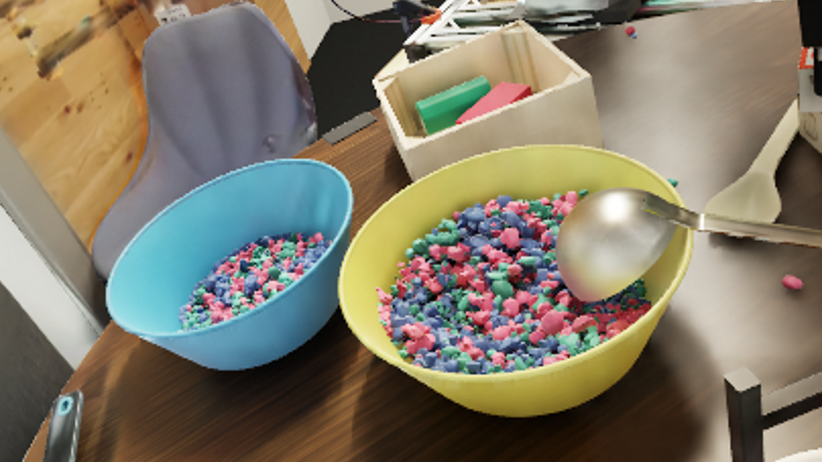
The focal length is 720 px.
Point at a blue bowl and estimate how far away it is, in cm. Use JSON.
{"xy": [302, 190], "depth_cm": 52.6}
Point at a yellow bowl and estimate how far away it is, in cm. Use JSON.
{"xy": [534, 397], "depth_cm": 31.9}
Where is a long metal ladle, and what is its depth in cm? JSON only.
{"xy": [613, 259], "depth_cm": 32.5}
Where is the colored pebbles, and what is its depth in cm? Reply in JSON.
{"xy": [511, 294], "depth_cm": 39.4}
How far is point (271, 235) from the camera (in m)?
0.549
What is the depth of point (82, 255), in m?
2.066
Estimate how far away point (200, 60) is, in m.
2.174
